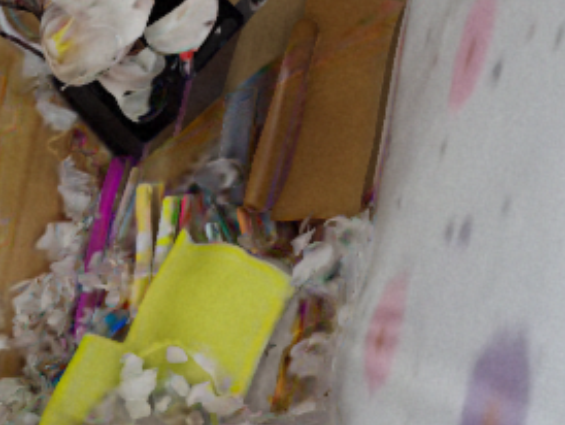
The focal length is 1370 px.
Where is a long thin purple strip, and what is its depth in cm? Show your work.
Position in the image: (95, 260)
Edge pixels: (91, 273), (117, 157)
Size in the image = sqrt((117 - 91)**2 + (273 - 157)**2) = 119 px
True size ~ 8.7 cm
Distance = focal length * true size / size in the image = 1370 * 8.7 / 119 = 100.2 cm
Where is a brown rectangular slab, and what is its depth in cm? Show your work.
Position in the image: (304, 153)
Edge pixels: (272, 97), (377, 119)
Size in the image = sqrt((377 - 272)**2 + (119 - 97)**2) = 107 px
True size ~ 7.6 cm
Distance = focal length * true size / size in the image = 1370 * 7.6 / 107 = 97.3 cm
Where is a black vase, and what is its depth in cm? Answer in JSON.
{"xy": [106, 42], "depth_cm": 82.5}
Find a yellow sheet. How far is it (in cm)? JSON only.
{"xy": [229, 333], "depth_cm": 92.4}
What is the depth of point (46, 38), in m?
0.83
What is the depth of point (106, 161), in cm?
97.1
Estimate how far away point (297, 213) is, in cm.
95.6
